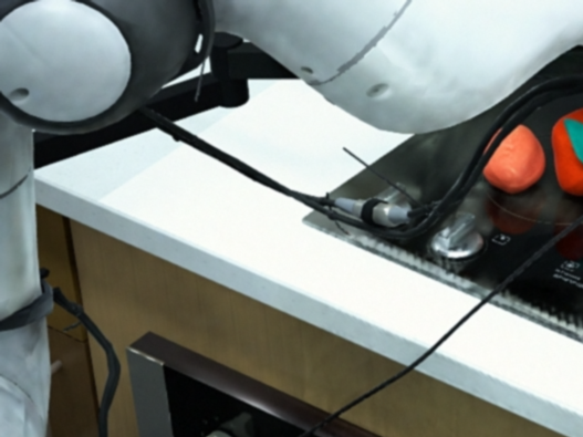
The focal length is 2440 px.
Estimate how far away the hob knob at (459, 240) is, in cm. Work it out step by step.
Physical span ≈ 3.0 cm
Edge pixels: (449, 225), (470, 255)
Apparent span = √((470 - 449)² + (255 - 225)²) = 37 px
Depth = focal length × physical span / apparent span = 2440 × 3.0 / 37 = 197.8 cm
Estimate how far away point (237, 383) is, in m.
2.095
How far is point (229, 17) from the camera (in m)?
1.221
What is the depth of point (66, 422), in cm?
233.0
